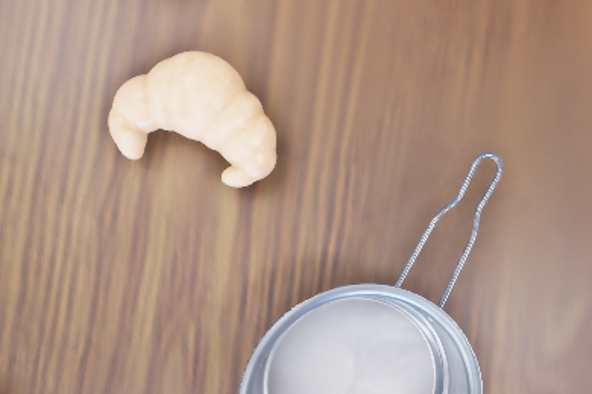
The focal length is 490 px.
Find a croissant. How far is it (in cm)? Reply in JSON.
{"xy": [199, 84], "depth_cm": 18.1}
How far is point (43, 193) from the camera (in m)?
0.200
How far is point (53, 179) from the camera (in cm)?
20.0
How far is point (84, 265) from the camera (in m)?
0.204
